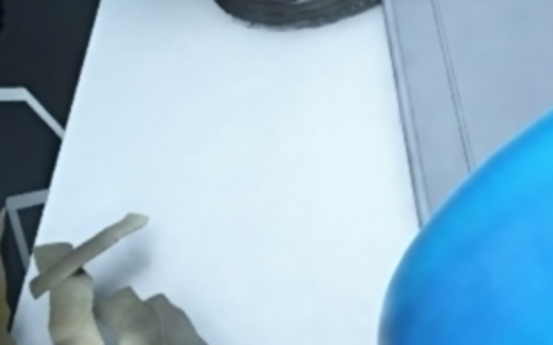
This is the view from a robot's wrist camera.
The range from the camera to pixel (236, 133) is 0.416m.
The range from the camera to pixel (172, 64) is 0.467m.
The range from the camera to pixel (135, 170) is 0.430m.
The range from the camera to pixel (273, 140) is 0.403m.
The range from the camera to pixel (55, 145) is 0.462m.
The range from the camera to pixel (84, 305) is 0.340m.
